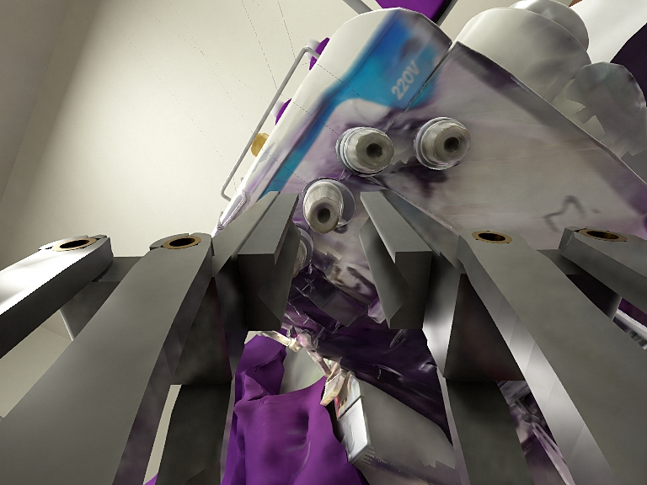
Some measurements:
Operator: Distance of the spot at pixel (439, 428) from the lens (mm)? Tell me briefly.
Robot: About 211 millimetres.
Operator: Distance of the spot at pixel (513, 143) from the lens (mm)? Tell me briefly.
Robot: About 157 millimetres.
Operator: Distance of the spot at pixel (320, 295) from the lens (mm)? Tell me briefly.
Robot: About 182 millimetres.
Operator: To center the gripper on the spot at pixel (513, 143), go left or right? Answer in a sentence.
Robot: I'm going with right.
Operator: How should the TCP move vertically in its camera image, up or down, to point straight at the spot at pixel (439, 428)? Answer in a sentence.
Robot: It's down.
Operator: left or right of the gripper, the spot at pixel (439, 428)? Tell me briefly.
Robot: Should be right.
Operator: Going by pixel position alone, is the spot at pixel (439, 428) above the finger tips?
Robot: No.
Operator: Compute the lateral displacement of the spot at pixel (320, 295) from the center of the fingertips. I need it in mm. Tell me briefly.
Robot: Just about 5 millimetres left.
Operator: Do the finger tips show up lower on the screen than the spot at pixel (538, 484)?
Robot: No.
